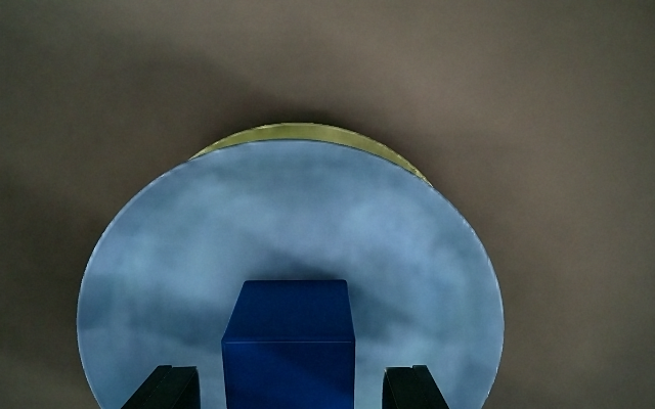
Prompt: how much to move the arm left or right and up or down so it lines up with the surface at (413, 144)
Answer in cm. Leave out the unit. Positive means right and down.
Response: 6.4, -10.2

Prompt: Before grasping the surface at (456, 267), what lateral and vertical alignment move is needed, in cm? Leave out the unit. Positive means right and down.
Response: 7.3, -4.0

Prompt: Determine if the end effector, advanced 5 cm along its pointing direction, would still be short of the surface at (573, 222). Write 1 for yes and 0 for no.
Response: 1

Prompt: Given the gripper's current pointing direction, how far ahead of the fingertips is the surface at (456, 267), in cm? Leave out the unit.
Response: 2.2

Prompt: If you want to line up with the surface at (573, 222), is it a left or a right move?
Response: right

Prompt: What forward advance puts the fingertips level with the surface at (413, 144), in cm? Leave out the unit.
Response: 7.0

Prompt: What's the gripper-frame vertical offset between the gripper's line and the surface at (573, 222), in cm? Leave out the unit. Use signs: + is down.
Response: -5.6

